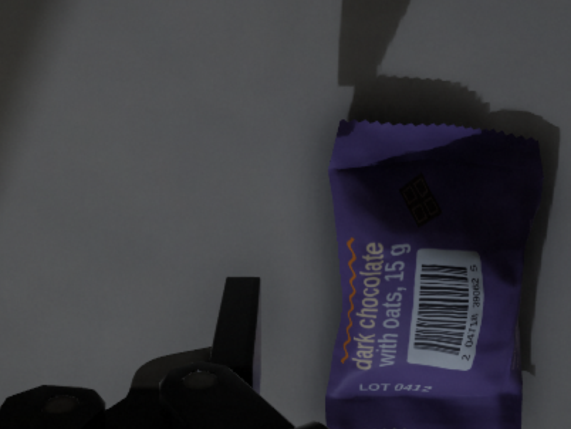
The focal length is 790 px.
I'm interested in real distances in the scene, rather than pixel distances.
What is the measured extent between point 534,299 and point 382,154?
0.055 metres

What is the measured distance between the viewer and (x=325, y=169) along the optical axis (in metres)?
0.184

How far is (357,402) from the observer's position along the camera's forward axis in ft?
0.642

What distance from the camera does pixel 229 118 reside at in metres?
0.181

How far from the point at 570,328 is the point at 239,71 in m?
0.104

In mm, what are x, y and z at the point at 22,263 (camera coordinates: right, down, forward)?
(-63, 12, 192)

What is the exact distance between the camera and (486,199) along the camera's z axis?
0.176m

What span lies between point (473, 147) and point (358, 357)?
2.21 inches

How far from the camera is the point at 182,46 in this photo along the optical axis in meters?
0.176

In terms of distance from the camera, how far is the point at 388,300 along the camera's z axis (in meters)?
0.178

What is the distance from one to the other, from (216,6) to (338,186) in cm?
4.9

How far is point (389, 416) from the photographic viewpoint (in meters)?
0.196

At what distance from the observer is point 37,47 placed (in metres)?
0.176

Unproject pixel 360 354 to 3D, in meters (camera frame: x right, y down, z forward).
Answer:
(0.018, 0.033, 0.187)

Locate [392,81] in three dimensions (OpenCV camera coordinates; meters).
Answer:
(0.024, -0.030, 0.178)

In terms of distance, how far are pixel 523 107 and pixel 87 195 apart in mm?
103

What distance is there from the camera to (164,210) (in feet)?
0.615
